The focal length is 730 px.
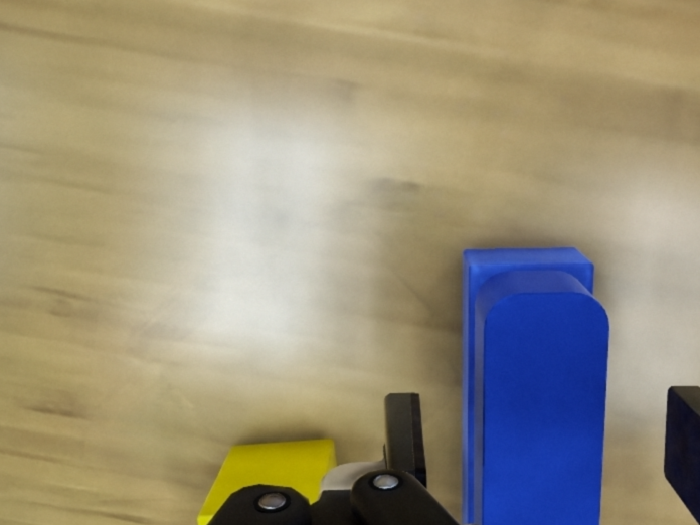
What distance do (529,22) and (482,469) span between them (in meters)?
0.113

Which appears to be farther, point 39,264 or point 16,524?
point 16,524

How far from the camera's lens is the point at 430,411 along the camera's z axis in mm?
212

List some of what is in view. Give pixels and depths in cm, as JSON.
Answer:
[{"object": "blue block", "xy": [541, 332], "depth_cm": 16.3}]

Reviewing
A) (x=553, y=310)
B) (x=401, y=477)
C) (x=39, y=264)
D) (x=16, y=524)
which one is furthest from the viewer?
(x=16, y=524)

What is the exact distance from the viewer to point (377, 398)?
0.697 ft

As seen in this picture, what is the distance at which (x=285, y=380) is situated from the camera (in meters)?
0.213

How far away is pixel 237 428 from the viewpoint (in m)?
0.218

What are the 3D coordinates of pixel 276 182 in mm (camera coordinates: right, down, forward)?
(-20, -22, 200)

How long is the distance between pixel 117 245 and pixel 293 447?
3.03 inches

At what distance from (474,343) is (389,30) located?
84 mm

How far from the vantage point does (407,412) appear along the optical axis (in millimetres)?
152

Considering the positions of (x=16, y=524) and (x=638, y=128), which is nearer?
(x=638, y=128)

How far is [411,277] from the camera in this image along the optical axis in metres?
0.203

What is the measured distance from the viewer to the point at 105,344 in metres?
0.214

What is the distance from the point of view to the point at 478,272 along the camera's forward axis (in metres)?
0.182

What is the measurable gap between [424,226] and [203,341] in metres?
0.072

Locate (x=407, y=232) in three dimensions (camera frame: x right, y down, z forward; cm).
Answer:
(1.6, -0.8, 20.1)
